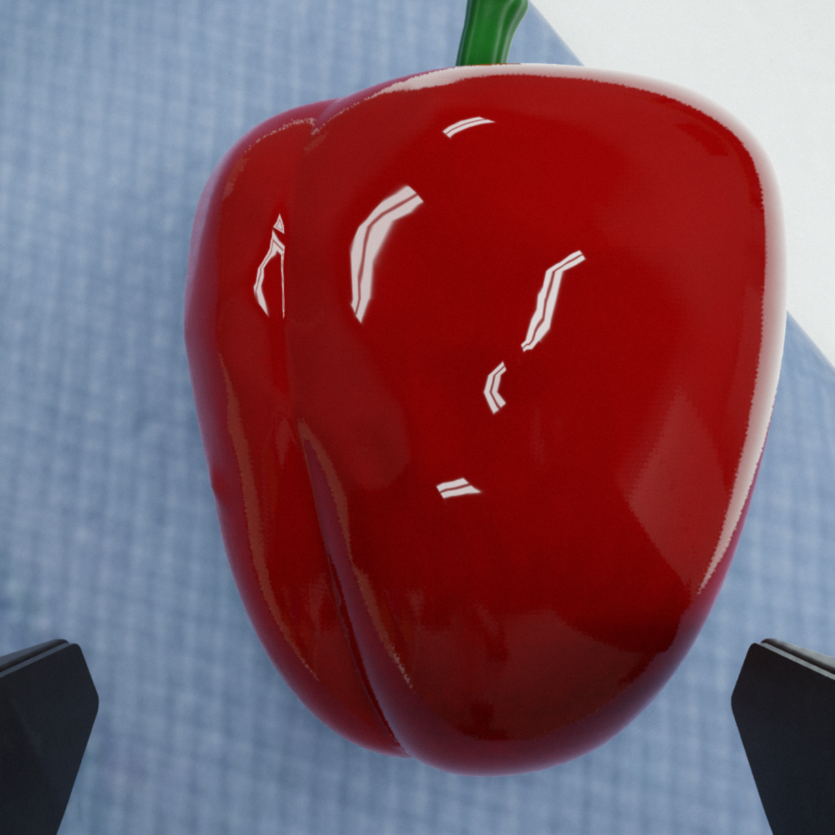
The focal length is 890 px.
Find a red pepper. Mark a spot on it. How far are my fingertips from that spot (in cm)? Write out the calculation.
Where the fingertips would meet: pixel (415, 668), depth ≈ 10.1 cm
Red pepper: pixel (492, 466), depth ≈ 8.8 cm
Ahead = object depth - fingertip depth = 8.8 - 10.1 = -1.3 cm
Right of the fingertips ≈ 0.8 cm
Down from the fingertips ≈ -2.4 cm
Straight-line distance = sqrt(ahead^2 + right^2 + down^2) = sqrt((-1.3)^2 + 0.8^2 + (-2.4)^2) = 2.8 cm
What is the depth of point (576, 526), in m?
0.090
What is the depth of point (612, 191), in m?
0.086
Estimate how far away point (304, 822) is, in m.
0.147
